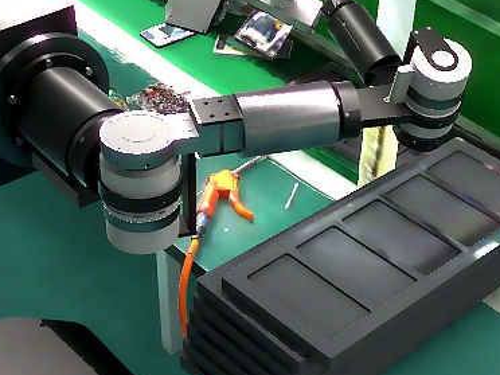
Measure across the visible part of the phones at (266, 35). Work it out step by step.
Physical span ≈ 7.9 cm
Edge pixels: (244, 22), (282, 44)
Span in the image = √((282 - 244)² + (44 - 22)²) = 44 px
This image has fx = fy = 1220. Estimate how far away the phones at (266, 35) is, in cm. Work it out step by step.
Distance = focal length · physical span / span in the image = 1220 · 7.9 / 44 = 219.0 cm
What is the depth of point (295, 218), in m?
2.15
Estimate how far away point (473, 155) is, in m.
2.00
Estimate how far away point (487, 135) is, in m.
2.36
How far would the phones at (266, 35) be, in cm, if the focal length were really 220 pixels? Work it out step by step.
Distance = focal length · physical span / span in the image = 220 · 7.9 / 44 = 39.5 cm
